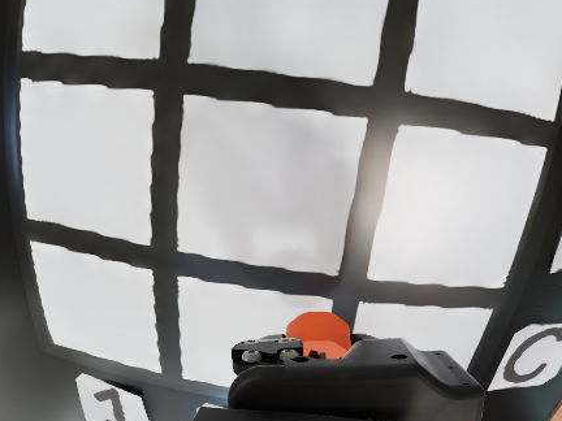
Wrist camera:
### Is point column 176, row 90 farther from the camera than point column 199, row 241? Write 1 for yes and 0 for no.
0

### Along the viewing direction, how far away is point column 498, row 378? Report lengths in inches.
9.2 inches

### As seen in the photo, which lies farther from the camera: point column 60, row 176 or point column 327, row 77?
point column 60, row 176

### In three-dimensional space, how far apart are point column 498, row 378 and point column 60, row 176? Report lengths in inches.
12.0 inches

